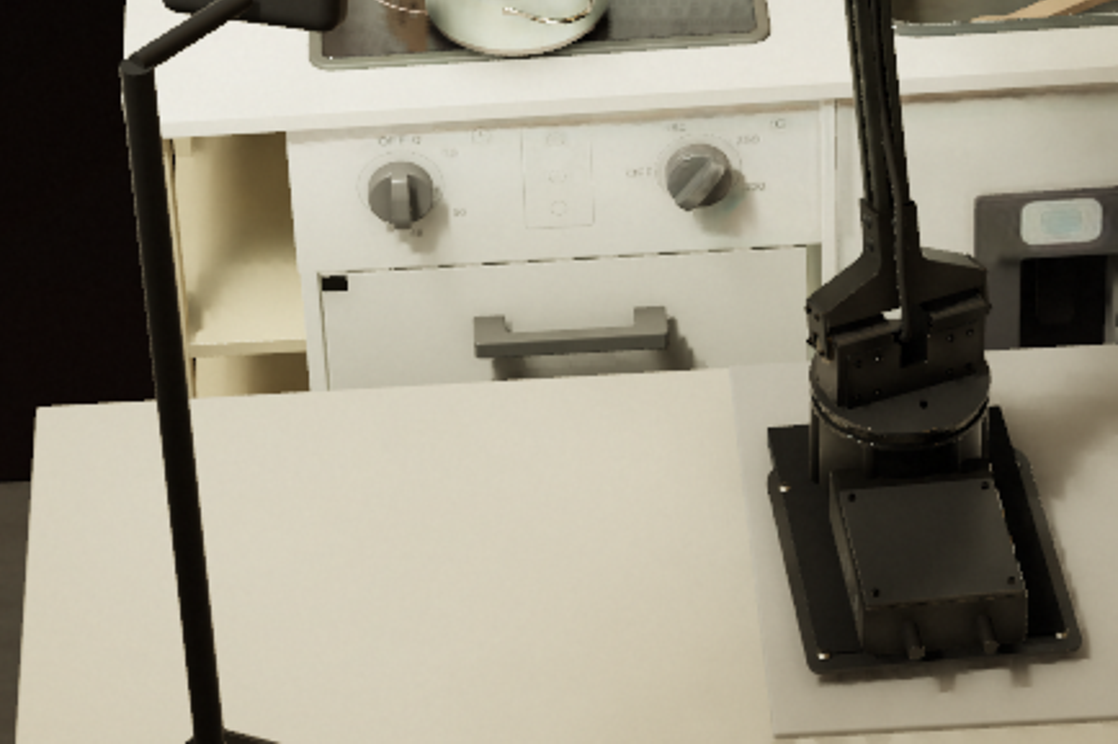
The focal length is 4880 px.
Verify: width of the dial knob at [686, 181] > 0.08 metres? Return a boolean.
false

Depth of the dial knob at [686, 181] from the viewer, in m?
2.94 metres

